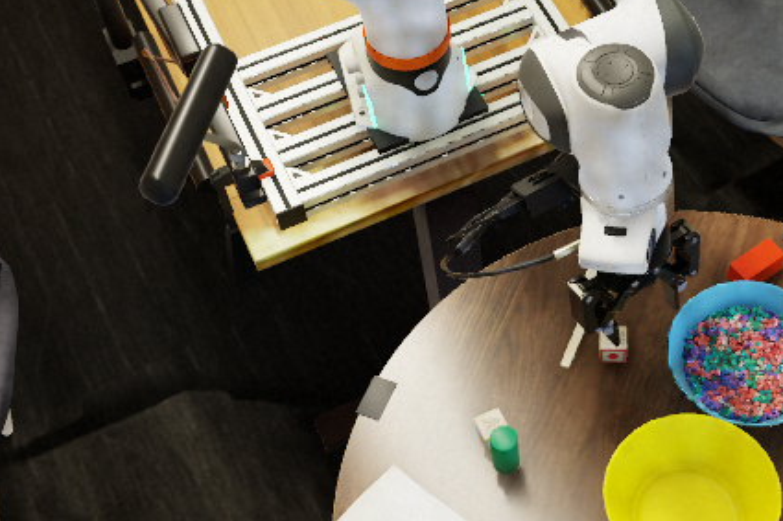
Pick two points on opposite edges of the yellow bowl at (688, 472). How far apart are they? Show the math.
Physical size: about 17.6 cm
Edges: (604, 496), (781, 496)
Size in pixels = 781 - 604 = 177 px
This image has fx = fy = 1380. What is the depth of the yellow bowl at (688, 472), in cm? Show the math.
Distance from the camera = focal length * physical size / size in pixels = 1380 * 17.6 / 177 = 137.2 cm
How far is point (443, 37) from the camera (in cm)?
182.8
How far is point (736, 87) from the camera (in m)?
2.37
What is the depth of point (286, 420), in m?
2.57
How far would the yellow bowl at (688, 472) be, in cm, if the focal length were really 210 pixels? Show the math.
Distance from the camera = focal length * physical size / size in pixels = 210 * 17.6 / 177 = 20.9 cm
